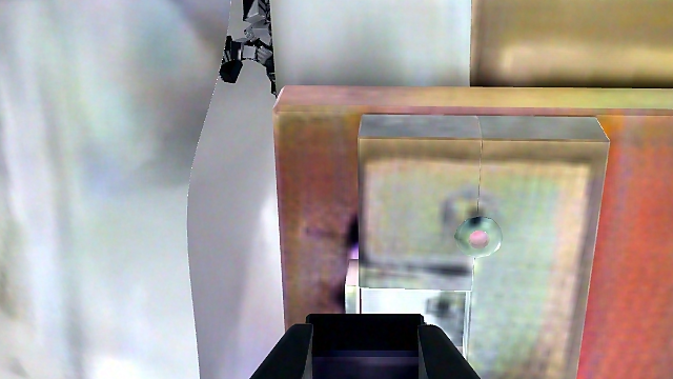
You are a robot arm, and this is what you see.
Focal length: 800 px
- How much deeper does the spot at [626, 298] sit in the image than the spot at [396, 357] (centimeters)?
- Around 2.5cm.
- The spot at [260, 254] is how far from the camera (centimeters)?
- Around 45.8cm.
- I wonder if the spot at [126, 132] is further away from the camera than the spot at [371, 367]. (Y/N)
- Y.
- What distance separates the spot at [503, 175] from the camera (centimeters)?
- Around 11.5cm.
